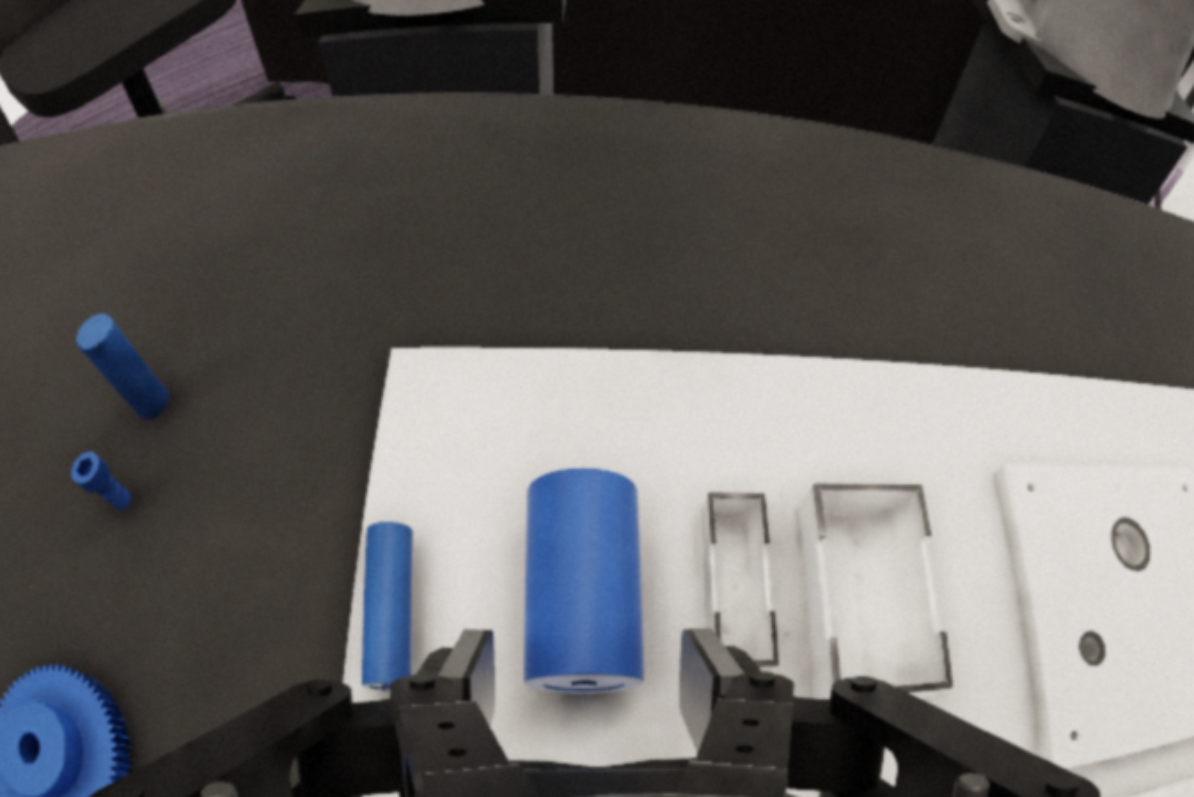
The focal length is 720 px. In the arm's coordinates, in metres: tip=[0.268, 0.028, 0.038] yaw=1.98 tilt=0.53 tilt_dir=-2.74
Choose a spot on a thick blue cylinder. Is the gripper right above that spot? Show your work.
Thick blue cylinder: at (570, 538)
Where the gripper would land: (584, 698)
Gap right in the picture ≈ -0.004 m
Gap up in the picture ≈ 0.038 m
Picture right, in the arm's axes = (cos(yaw), sin(yaw)) = (cos(1.98), sin(1.98)) = (-0.398, 0.917)
Picture up, in the arm's axes = (-sin(yaw), cos(yaw)) = (-0.917, -0.398)
Move = gap right * picture right + gap up * picture up = -0.004 * (-0.398, 0.917) + 0.038 * (-0.917, -0.398) = (-0.033, -0.019) m
Goal = tip + move = (0.268, 0.028) + (-0.033, -0.019) = (0.235, 0.009) m
Length of the move = sqrt((-0.033)^2 + (-0.019)^2) = 0.038 m
Lined up (within 0.02 m)? 0.038 >= 0.02, so no
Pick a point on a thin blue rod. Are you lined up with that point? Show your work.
Thin blue rod: at (380, 616)
Where the gripper would land: (584, 698)
Gap right in the picture ≈ -0.059 m
Gap up in the picture ≈ 0.020 m
Picture right, in the arm's axes = (cos(yaw), sin(yaw)) = (cos(1.98), sin(1.98)) = (-0.398, 0.917)
Picture up, in the arm's axes = (-sin(yaw), cos(yaw)) = (-0.917, -0.398)
Move = gap right * picture right + gap up * picture up = -0.059 * (-0.398, 0.917) + 0.020 * (-0.917, -0.398) = (0.005, -0.062) m
Goal = tip + move = (0.268, 0.028) + (0.005, -0.062) = (0.273, -0.034) m
Length of the move = sqrt(0.005^2 + (-0.062)^2) = 0.062 m
Lined up (within 0.02 m)? 0.062 >= 0.02, so no
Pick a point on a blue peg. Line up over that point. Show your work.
Blue peg: at (112, 348)
Where the gripper would land: (584, 698)
Gap right in the picture ≈ -0.166 m
Gap up in the picture ≈ 0.105 m
Picture right, in the arm's axes = (cos(yaw), sin(yaw)) = (cos(1.98), sin(1.98)) = (-0.398, 0.917)
Picture up, in the arm's axes = (-sin(yaw), cos(yaw)) = (-0.917, -0.398)
Move = gap right * picture right + gap up * picture up = -0.166 * (-0.398, 0.917) + 0.105 * (-0.917, -0.398) = (-0.030, -0.194) m
Goal = tip + move = (0.268, 0.028) + (-0.030, -0.194) = (0.238, -0.166) m
Length of the move = sqrt((-0.030)^2 + (-0.194)^2) = 0.196 m
Lined up before moving (within 0.02 m)? 0.196 >= 0.02, so no
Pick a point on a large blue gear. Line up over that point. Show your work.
Large blue gear: at (62, 723)
Where the gripper would land: (584, 698)
Gap right in the picture ≈ -0.169 m
Gap up in the picture ≈ -0.023 m
Picture right, in the arm's axes = (cos(yaw), sin(yaw)) = (cos(1.98), sin(1.98)) = (-0.398, 0.917)
Picture up, in the arm's axes = (-sin(yaw), cos(yaw)) = (-0.917, -0.398)
Move = gap right * picture right + gap up * picture up = -0.169 * (-0.398, 0.917) + (-0.023) * (-0.917, -0.398) = (0.088, -0.146) m
Goal = tip + move = (0.268, 0.028) + (0.088, -0.146) = (0.356, -0.118) m
Length of the move = sqrt(0.088^2 + (-0.146)^2) = 0.170 m
Lined up before moving (within 0.02 m)? 0.170 >= 0.02, so no
